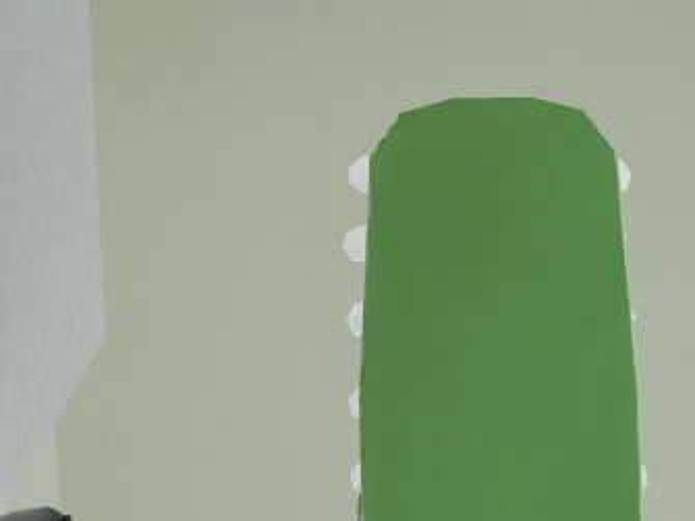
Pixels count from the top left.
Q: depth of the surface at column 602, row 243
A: Somewhere near 0.151 m.
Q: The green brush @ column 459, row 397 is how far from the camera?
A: 0.147 m, roughly.
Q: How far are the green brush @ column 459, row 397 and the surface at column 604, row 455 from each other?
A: Looks like 0.014 m.
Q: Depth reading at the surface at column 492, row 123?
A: 0.155 m from the camera.
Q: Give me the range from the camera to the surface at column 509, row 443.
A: Estimated at 0.145 m.
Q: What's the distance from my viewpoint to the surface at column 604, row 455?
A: Maybe 0.144 m.
